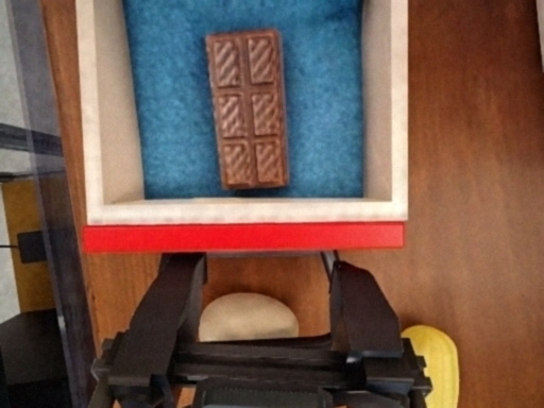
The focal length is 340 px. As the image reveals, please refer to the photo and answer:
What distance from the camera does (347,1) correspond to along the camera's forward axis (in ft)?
0.464

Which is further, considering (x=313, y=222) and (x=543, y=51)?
(x=543, y=51)

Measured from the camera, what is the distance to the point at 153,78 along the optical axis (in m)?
0.146

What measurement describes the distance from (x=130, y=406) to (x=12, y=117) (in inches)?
38.75

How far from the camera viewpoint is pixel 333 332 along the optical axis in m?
0.123

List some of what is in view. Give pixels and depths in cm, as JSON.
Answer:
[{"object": "brown chocolate bar", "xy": [243, 157], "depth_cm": 14.4}, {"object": "red-fronted drawer", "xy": [106, 118], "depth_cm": 12.2}]

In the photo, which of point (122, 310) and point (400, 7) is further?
point (122, 310)

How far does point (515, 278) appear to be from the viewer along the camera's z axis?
210 mm

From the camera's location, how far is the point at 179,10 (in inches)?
5.36

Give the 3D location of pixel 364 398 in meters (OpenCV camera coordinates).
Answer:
(0.024, 0.050, 0.089)

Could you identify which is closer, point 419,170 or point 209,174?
point 209,174

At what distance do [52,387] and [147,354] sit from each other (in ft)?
1.340

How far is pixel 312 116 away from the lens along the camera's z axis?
0.491 feet

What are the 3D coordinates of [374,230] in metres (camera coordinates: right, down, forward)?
(0.036, 0.009, 0.119)

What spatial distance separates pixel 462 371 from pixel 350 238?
6.27 inches

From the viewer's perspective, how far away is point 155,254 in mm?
203

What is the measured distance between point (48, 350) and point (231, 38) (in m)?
0.536

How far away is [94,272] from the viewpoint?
20.3cm
